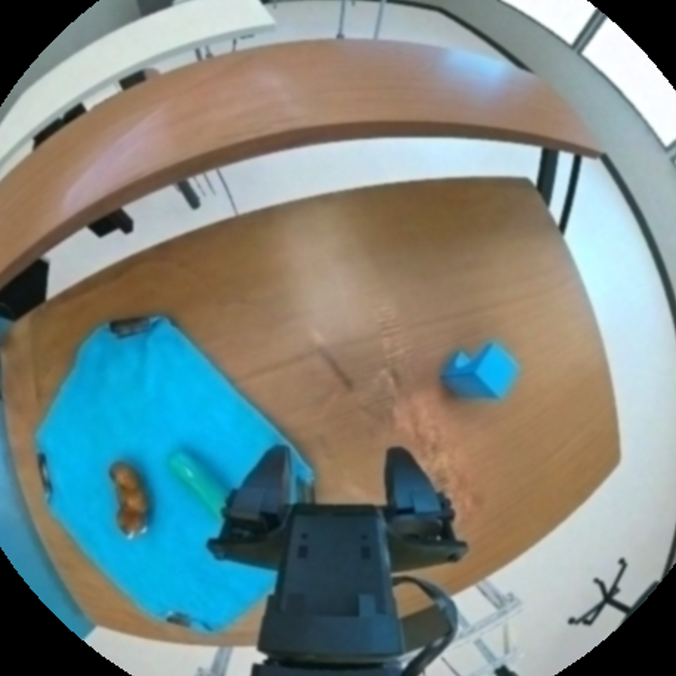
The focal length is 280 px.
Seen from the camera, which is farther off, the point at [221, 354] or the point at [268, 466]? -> The point at [221, 354] lies farther out.
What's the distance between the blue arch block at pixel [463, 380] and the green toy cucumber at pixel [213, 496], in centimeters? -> ~21.1 cm
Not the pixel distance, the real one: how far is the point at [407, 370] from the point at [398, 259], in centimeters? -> The distance is about 10.2 cm.
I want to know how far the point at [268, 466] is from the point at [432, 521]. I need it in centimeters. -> Roughly 7.7 cm.
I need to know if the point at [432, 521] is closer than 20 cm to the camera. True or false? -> true
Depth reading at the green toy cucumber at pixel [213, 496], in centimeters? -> Estimated at 17.9 cm.
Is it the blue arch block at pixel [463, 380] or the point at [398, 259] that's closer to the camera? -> The blue arch block at pixel [463, 380] is closest.
